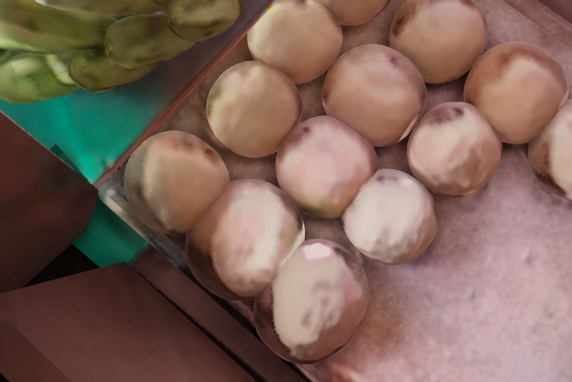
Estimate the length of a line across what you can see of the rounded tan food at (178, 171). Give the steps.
Physical size ≈ 7.5 cm
Opposite edges: (139, 218), (204, 141)
Size in the image = √((204 − 139)² + (218 − 141)²) = 101 px
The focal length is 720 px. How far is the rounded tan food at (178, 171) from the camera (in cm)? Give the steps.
Depth = focal length × physical size ÷ size in the image = 720 × 7.5 ÷ 101 = 53.5 cm
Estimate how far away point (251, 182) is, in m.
0.544
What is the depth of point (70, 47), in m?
0.436
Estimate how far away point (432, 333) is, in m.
0.541
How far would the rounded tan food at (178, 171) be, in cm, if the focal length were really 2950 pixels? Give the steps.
Depth = focal length × physical size ÷ size in the image = 2950 × 7.5 ÷ 101 = 219.1 cm
